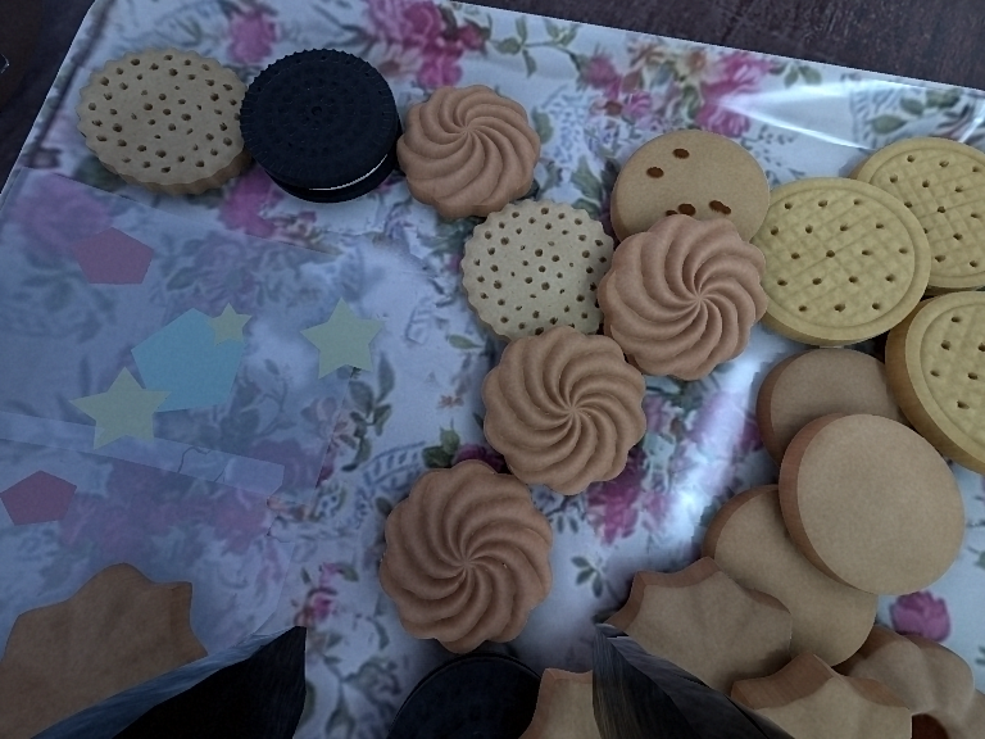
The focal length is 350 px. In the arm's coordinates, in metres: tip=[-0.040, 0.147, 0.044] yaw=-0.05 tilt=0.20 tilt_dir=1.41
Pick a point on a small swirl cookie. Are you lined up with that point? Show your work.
Small swirl cookie: at (448, 533)
Going straight down, the gripper lands at: (456, 616)
Error right in the picture ≈ -0.002 m
Error up in the picture ≈ 0.019 m
Picture right, in the arm's axes = (cos(yaw), sin(yaw)) = (cos(-0.05), sin(-0.05)) = (0.999, -0.050)
Picture up, in the arm's axes = (-sin(yaw), cos(yaw)) = (0.050, 0.999)
Move = error right × picture right + error up × picture up = -0.002 × (0.999, -0.050) + 0.019 × (0.050, 0.999) = (-0.001, 0.019) m
Goal = tip + move = (-0.040, 0.147) + (-0.001, 0.019) = (-0.041, 0.166) m
Length of the move = √((-0.001)² + 0.019²) = 0.019 m
Lined up (within 0.02 m)? 0.019 < 0.02, so yes
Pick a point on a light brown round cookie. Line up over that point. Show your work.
Light brown round cookie: at (911, 504)
Going straight down, the gripper lands at: (456, 616)
Error right in the picture ≈ 0.107 m
Error up in the picture ≈ 0.025 m
Picture right, in the arm's axes = (cos(yaw), sin(yaw)) = (cos(-0.05), sin(-0.05)) = (0.999, -0.050)
Picture up, in the arm's axes = (-sin(yaw), cos(yaw)) = (0.050, 0.999)
Move = error right × picture right + error up × picture up = 0.107 × (0.999, -0.050) + 0.025 × (0.050, 0.999) = (0.108, 0.020) m
Goal = tip + move = (-0.040, 0.147) + (0.108, 0.020) = (0.068, 0.167) m
Length of the move = √(0.108² + 0.020²) = 0.110 m
Lined up to begin with (within 0.02 m)? 0.110 ≥ 0.02, so no
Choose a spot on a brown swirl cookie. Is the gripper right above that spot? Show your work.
Brown swirl cookie: at (686, 273)
Going straight down, the gripper lands at: (456, 616)
Error right in the picture ≈ 0.057 m
Error up in the picture ≈ 0.081 m
Picture right, in the arm's axes = (cos(yaw), sin(yaw)) = (cos(-0.05), sin(-0.05)) = (0.999, -0.050)
Picture up, in the arm's axes = (-sin(yaw), cos(yaw)) = (0.050, 0.999)
Move = error right × picture right + error up × picture up = 0.057 × (0.999, -0.050) + 0.081 × (0.050, 0.999) = (0.061, 0.078) m
Goal = tip + move = (-0.040, 0.147) + (0.061, 0.078) = (0.021, 0.225) m
Length of the move = √(0.061² + 0.078²) = 0.099 m
Lined up (within 0.02 m)? 0.099 ≥ 0.02, so no
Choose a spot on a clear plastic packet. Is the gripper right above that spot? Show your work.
Clear plastic packet: at (126, 293)
Going straight down, the gripper lands at: (456, 616)
Error right in the picture ≈ -0.095 m
Error up in the picture ≈ 0.081 m
Picture right, in the arm's axes = (cos(yaw), sin(yaw)) = (cos(-0.05), sin(-0.05)) = (0.999, -0.050)
Picture up, in the arm's axes = (-sin(yaw), cos(yaw)) = (0.050, 0.999)
Move = error right × picture right + error up × picture up = -0.095 × (0.999, -0.050) + 0.081 × (0.050, 0.999) = (-0.091, 0.086) m
Goal = tip + move = (-0.040, 0.147) + (-0.091, 0.086) = (-0.131, 0.233) m
Length of the move = √((-0.091)² + 0.086²) = 0.125 m
Lined up (within 0.02 m)? 0.125 ≥ 0.02, so no
